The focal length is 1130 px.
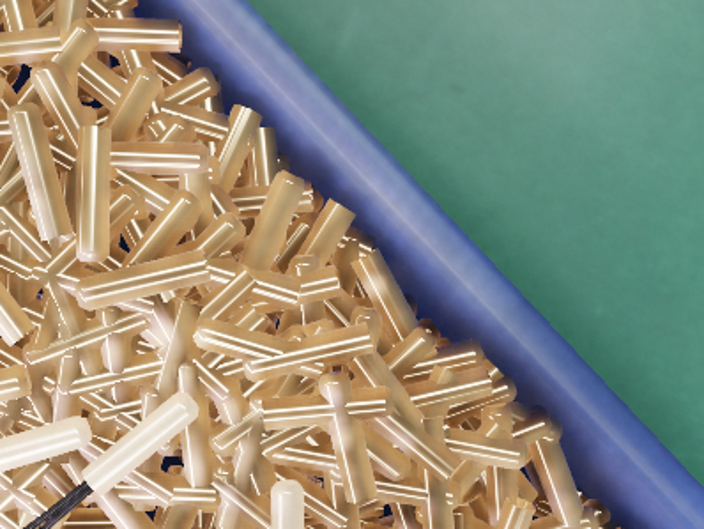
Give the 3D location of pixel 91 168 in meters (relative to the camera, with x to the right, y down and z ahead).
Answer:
(-0.045, -0.016, 0.192)

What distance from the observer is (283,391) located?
0.656 feet

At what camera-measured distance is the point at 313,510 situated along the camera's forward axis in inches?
7.96

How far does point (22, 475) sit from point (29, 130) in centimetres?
6.1

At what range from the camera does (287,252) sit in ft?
0.679

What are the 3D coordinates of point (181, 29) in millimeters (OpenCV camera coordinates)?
(-31, -42, 206)

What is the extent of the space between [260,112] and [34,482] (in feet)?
0.260

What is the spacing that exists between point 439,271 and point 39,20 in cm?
8.5

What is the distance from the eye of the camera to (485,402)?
208mm

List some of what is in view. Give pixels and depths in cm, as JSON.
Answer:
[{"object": "white cylindrical component", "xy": [285, 508], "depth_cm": 19.5}]

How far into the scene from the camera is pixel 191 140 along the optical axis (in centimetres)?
20.3

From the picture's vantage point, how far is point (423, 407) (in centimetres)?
20.4

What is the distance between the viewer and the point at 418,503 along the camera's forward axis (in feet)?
0.666

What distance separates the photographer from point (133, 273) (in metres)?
0.191
